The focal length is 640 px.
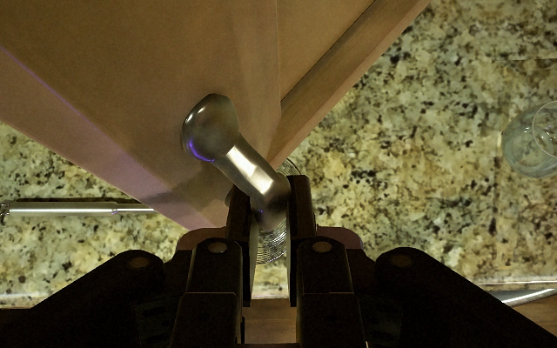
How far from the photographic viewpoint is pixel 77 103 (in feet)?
0.295

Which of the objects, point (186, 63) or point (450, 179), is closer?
point (186, 63)

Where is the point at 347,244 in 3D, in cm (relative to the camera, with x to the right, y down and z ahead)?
(1.8, 1.8, 16.3)

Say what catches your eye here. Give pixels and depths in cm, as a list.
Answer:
- metal utensil (135, 208): 77.7 cm

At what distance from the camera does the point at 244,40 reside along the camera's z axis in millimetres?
132

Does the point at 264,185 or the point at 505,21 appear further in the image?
the point at 505,21

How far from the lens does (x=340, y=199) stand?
794 mm

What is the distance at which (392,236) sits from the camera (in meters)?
0.785

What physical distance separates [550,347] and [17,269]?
2.513 ft

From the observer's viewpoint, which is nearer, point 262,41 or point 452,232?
point 262,41

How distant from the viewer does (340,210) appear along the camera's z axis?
0.792 m

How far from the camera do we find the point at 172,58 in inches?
4.16

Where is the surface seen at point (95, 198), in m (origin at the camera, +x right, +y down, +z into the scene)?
(-0.228, 0.031, 0.800)

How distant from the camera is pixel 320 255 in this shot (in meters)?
0.150

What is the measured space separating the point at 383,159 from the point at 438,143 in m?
0.072

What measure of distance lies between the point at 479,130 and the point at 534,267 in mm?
180

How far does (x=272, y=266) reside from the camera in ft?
2.563

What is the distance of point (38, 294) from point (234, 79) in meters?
0.718
